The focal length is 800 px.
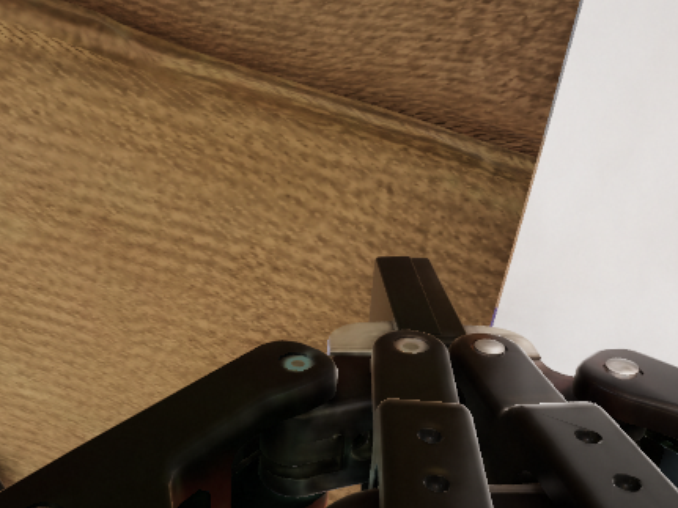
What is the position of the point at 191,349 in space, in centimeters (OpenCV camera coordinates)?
(-3.9, 2.5, 20.5)

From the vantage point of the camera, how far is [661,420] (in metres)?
0.118

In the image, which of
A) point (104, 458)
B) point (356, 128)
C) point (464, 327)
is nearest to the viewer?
point (104, 458)

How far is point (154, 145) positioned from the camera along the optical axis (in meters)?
0.189

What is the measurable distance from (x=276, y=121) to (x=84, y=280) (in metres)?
0.062

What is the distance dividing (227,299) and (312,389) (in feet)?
0.296

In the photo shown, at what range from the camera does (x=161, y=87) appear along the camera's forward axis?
19.1 centimetres

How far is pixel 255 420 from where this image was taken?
0.109 meters

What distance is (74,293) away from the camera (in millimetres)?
194

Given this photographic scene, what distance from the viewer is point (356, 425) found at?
122 mm

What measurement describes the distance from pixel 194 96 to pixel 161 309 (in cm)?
5.3

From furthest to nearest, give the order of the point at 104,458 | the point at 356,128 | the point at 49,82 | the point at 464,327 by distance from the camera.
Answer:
the point at 356,128 > the point at 49,82 > the point at 464,327 > the point at 104,458

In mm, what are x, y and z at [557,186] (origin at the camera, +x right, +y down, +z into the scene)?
(39, -12, 151)

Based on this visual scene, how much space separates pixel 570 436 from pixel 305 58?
0.130 m

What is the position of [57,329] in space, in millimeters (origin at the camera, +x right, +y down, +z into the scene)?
(-72, 19, 196)

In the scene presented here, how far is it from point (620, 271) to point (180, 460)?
0.332ft

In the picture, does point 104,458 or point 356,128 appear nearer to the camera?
point 104,458

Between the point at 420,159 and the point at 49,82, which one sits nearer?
the point at 49,82

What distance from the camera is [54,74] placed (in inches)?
7.19

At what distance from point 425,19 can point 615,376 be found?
4.09 inches

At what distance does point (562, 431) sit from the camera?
0.101m

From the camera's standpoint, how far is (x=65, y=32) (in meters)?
0.187
